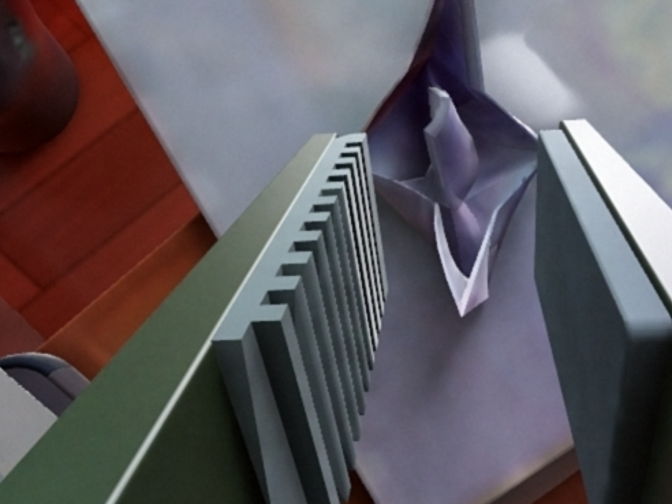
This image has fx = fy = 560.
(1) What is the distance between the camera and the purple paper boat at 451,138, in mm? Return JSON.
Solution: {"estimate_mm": 111}
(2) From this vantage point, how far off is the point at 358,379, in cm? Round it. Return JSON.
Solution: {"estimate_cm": 6}
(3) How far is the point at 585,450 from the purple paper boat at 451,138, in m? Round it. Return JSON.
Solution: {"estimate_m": 0.08}
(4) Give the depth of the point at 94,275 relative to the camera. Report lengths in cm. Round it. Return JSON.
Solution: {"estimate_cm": 92}
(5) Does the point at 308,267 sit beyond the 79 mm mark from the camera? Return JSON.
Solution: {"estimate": false}
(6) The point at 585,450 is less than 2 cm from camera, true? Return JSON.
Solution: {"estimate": false}
